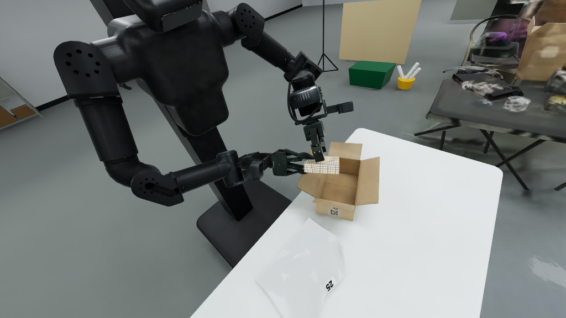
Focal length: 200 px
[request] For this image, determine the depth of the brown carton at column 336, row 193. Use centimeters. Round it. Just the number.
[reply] 80
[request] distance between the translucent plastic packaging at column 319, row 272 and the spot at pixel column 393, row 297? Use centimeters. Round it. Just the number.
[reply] 20
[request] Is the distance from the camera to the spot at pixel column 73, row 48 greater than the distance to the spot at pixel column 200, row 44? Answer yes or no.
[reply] no
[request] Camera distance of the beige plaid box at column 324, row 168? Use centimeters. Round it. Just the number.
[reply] 58
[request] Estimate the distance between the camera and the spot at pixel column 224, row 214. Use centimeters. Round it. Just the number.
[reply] 146
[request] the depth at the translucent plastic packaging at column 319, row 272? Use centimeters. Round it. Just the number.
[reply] 60
